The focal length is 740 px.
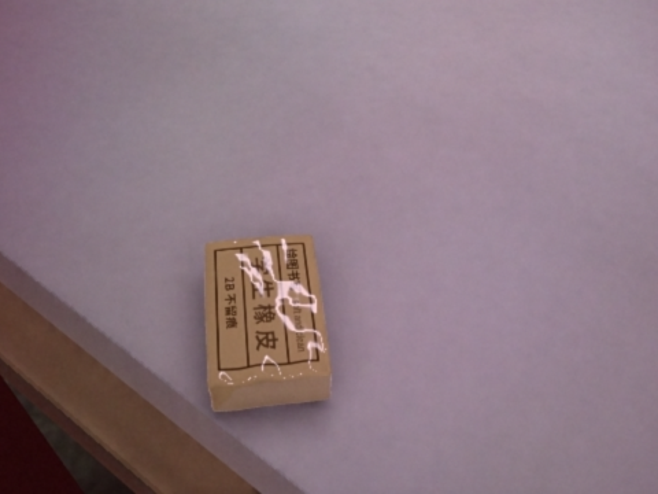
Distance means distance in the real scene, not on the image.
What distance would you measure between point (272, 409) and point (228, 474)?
0.073 feet

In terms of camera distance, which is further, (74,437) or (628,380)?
(74,437)

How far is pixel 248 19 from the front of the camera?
218mm

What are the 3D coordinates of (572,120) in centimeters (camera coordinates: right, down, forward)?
(6.4, -3.4, 19.3)

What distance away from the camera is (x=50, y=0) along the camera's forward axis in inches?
8.72

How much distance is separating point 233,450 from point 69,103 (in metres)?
0.103

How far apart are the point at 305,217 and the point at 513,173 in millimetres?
53

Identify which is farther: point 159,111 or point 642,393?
point 159,111

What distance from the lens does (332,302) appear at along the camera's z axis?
0.508 ft

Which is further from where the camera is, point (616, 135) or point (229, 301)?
point (616, 135)

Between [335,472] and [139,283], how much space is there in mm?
58

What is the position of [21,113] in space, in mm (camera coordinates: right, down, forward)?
(-77, -34, 190)

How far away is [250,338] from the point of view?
13.6cm

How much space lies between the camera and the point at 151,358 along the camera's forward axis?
14.6 centimetres

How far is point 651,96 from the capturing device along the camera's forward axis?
200 mm

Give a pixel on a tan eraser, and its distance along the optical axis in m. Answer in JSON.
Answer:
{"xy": [248, 357], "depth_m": 0.134}

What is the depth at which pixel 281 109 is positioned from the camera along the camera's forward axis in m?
0.193

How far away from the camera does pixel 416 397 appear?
0.463ft
